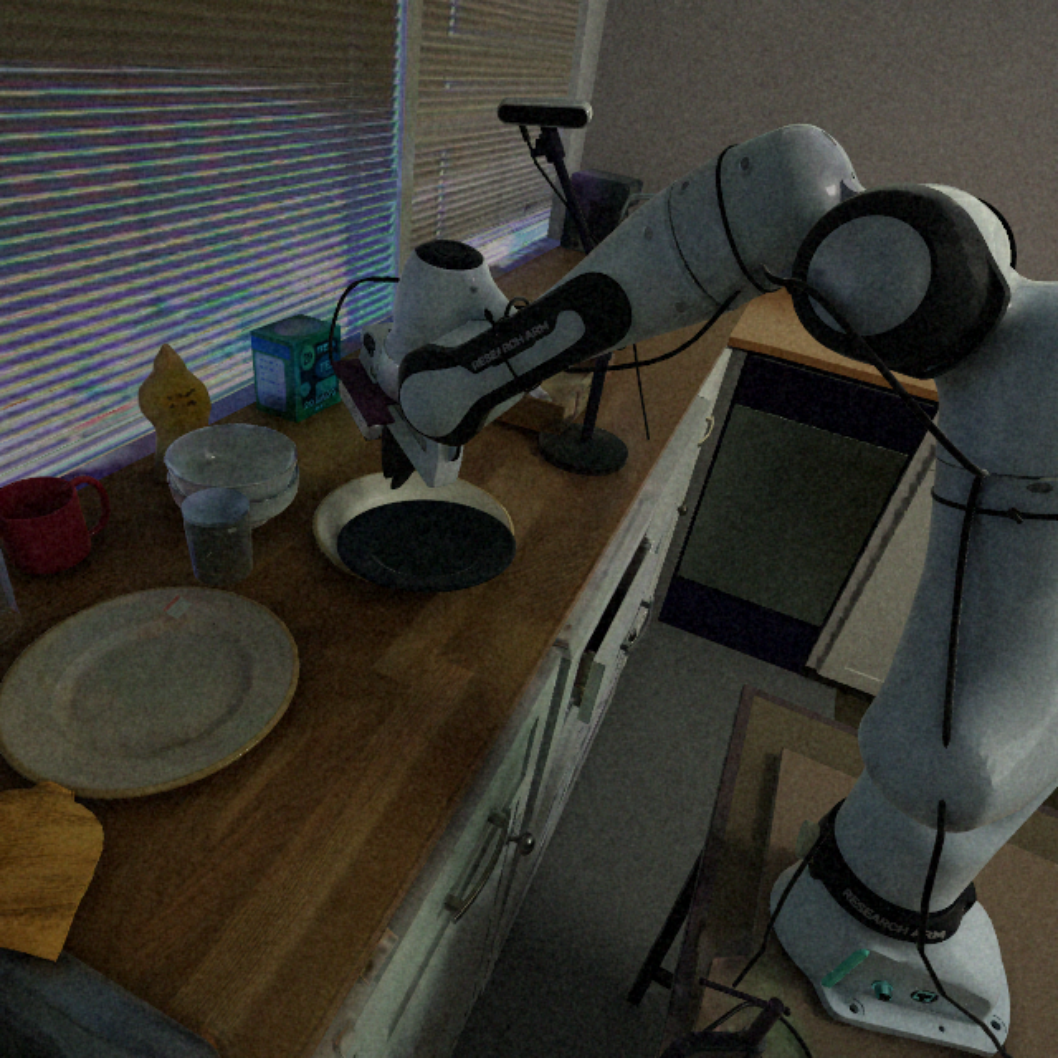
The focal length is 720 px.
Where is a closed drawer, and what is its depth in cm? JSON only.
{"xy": [432, 890], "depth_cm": 61.8}
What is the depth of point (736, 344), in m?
1.82
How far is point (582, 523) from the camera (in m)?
1.04
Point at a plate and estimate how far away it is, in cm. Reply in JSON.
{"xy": [167, 675], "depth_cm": 71.1}
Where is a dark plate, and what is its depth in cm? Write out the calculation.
Location: (485, 544)
Opposite edges: (337, 546), (515, 546)
Size in the image = 515 - 337 = 178 px
Physical size ~ 21.7 cm
Distance = focal length * physical size / size in the image = 720 * 21.7 / 178 = 87.8 cm
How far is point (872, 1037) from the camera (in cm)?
65.8
